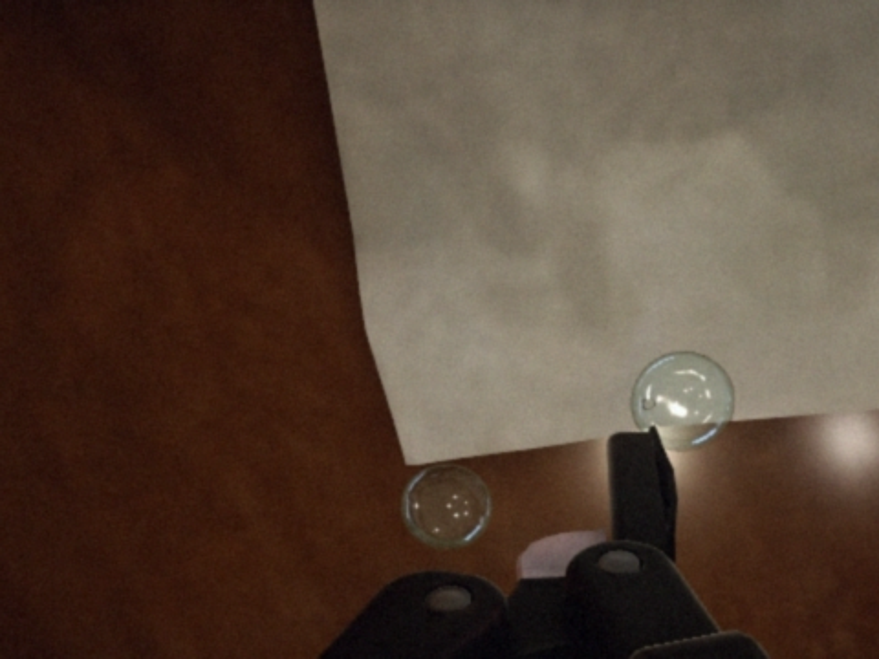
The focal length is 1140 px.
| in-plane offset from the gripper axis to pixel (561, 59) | Left 1.3 inches, up 2.3 inches. |
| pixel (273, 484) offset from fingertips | Left 3.6 inches, down 0.9 inches, forward 1.9 inches. |
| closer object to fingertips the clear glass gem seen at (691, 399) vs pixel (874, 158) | The clear glass gem seen at (691, 399). |
